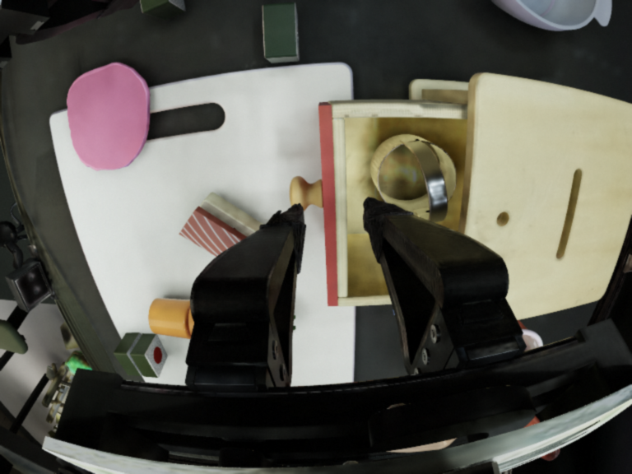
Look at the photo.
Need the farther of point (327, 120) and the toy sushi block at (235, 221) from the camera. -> toy sushi block at (235, 221)
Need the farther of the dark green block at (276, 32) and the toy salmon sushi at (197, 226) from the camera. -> toy salmon sushi
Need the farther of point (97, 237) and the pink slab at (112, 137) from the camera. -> point (97, 237)
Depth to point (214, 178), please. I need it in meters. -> 0.25
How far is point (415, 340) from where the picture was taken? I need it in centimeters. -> 10
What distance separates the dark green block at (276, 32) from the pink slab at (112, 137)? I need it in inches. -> 6
